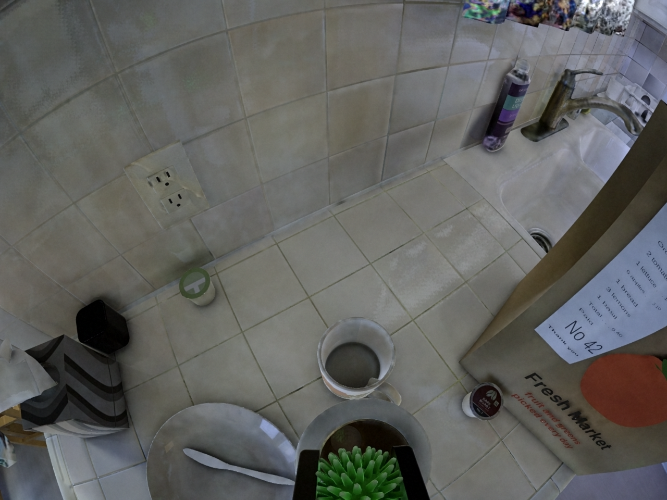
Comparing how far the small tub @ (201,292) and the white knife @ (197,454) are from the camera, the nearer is the white knife.
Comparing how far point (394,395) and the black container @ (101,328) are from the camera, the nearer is point (394,395).
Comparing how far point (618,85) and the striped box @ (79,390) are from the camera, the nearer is the striped box @ (79,390).
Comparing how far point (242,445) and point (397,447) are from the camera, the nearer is point (397,447).
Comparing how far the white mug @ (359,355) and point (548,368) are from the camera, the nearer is point (548,368).
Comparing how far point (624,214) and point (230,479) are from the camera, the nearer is point (624,214).
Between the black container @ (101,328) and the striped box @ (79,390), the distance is 0.171 m.
